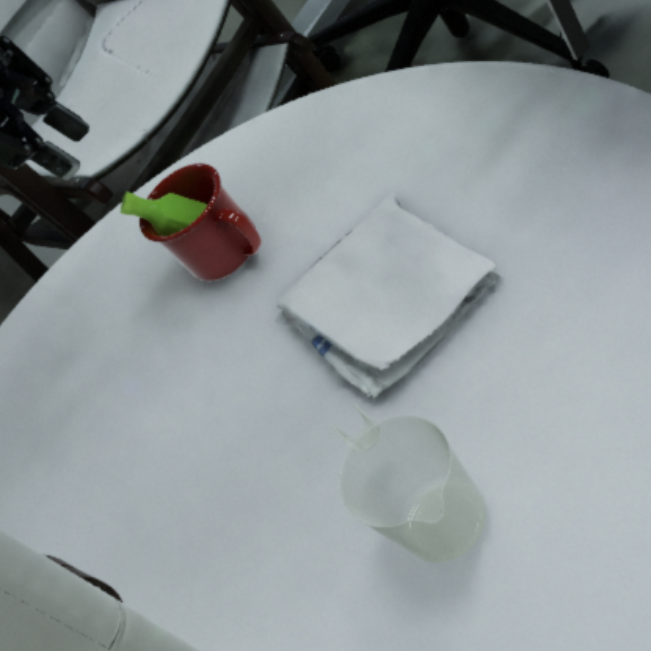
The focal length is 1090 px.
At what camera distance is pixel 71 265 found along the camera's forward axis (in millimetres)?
1197

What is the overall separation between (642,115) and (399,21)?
1629mm

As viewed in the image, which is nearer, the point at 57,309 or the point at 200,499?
the point at 200,499

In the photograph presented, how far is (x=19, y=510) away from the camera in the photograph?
1.015 meters

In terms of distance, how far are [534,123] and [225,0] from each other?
33.22 inches

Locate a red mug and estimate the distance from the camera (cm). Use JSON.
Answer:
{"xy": [236, 240], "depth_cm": 102.8}

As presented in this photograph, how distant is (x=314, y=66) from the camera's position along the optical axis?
6.160 ft

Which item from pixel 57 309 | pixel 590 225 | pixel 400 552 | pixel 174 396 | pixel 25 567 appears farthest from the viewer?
pixel 57 309

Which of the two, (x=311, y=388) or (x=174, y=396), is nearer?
(x=311, y=388)

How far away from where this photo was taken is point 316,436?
2.900ft

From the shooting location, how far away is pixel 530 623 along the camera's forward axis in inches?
27.78

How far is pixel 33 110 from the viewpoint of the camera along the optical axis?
95.6cm

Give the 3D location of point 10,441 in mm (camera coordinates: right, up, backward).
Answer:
(-315, -116, -1079)

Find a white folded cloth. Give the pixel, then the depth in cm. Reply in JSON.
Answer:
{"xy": [388, 314], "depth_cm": 89.0}

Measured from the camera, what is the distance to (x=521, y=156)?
3.099ft

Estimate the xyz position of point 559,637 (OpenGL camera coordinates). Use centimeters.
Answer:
(14.8, -19.8, -69.1)

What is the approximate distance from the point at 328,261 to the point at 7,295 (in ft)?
4.259

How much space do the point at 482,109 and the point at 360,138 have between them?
5.09 inches

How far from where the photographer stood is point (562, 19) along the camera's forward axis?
3.125ft

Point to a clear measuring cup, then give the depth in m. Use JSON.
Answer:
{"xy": [424, 472], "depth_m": 0.788}
